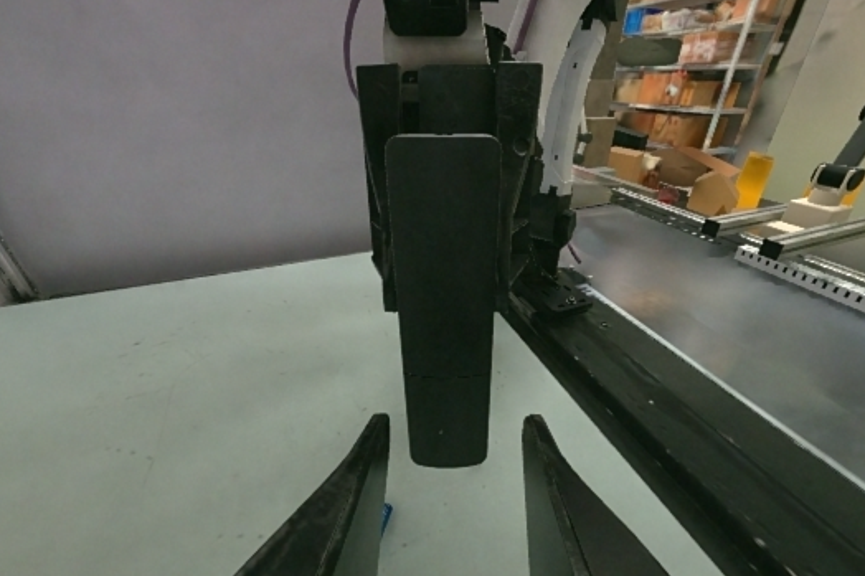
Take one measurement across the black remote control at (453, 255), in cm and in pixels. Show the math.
Physical span ≈ 3.8 cm
Edges: (392, 255), (496, 255)
Apparent span = 496 - 392 = 104 px
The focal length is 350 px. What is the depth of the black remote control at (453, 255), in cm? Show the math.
Distance from the camera = focal length × physical span / apparent span = 350 × 3.8 / 104 = 12.8 cm
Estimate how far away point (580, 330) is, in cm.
47.7
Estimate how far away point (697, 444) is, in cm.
32.9
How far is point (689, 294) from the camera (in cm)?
56.8
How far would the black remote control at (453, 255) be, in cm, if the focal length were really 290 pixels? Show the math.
Distance from the camera = focal length × physical span / apparent span = 290 × 3.8 / 104 = 10.6 cm
